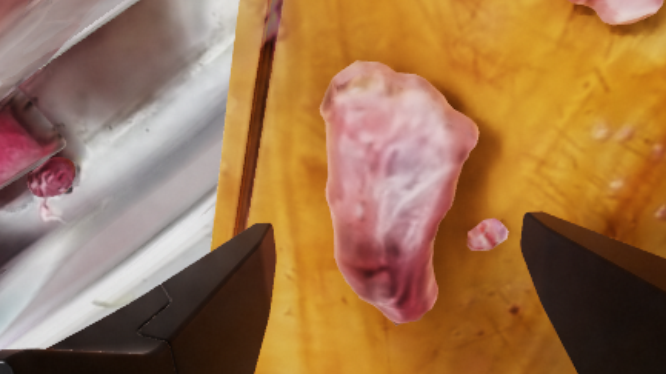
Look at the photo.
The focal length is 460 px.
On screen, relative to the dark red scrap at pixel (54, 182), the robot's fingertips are lower.
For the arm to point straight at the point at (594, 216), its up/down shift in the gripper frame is 0.014 metres down.
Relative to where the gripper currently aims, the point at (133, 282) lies 0.102 metres to the left and 0.056 metres down.
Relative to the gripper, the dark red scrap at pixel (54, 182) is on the left.
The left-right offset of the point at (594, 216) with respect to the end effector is 0.069 metres to the right.
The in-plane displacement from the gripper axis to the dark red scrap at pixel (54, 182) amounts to 0.210 metres to the left and 0.065 metres down.
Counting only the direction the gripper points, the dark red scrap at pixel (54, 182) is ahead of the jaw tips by 0.196 metres.
